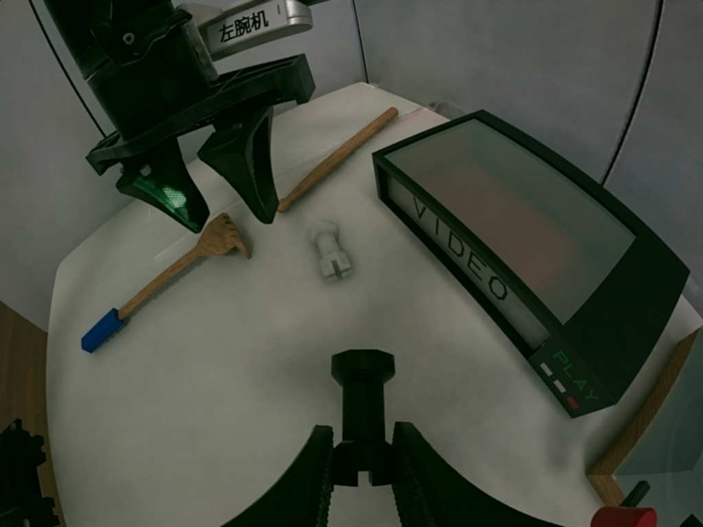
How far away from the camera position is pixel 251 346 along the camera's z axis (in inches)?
8.09

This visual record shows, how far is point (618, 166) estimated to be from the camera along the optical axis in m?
0.185

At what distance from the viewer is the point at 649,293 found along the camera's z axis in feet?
0.391

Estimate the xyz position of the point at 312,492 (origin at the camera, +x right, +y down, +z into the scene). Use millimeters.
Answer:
(-9, 51, 54)

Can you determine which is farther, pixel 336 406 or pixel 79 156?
pixel 79 156

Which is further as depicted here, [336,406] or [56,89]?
[56,89]

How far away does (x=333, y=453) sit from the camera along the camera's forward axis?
8.2 centimetres

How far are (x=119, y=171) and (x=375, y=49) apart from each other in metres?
0.416

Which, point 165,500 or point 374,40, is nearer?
point 165,500

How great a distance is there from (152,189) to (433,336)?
20.2cm

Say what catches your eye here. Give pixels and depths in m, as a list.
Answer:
- black rook [350, 368]: 0.093 m
- drumstick [355, 144]: 0.310 m
- black box [543, 251]: 0.155 m
- white rook [333, 265]: 0.216 m

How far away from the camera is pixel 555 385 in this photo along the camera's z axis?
142 mm

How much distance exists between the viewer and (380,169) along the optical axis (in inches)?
9.36

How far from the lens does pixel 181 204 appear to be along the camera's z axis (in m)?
0.182

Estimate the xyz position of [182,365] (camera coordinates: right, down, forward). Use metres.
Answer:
(-0.134, 0.081, 0.204)

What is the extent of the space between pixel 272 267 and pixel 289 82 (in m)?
0.161

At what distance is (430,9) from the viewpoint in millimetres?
251

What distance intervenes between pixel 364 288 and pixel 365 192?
103 millimetres
